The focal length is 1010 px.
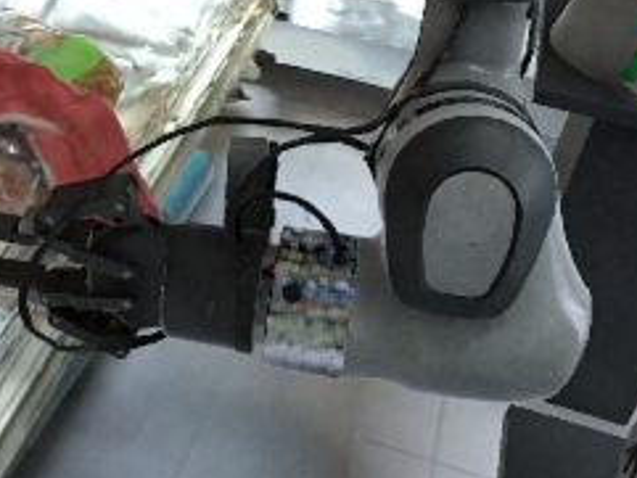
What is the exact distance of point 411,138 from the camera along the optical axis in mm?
561

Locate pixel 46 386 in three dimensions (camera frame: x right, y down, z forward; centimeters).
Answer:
(-19.5, 10.7, 70.6)

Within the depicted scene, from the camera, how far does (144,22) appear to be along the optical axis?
1.028 metres

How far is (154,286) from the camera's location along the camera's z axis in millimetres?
624

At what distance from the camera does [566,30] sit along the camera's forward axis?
835 millimetres

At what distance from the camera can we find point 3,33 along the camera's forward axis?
0.920 metres

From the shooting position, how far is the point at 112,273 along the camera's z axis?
61.3 centimetres

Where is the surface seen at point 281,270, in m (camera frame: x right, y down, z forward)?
(-0.023, 0.018, 0.592)

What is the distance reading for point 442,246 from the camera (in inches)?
21.95

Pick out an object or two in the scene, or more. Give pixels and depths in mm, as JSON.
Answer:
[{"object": "red cloth", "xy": [43, 112], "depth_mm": 738}]

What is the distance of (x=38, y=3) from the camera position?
39.66 inches
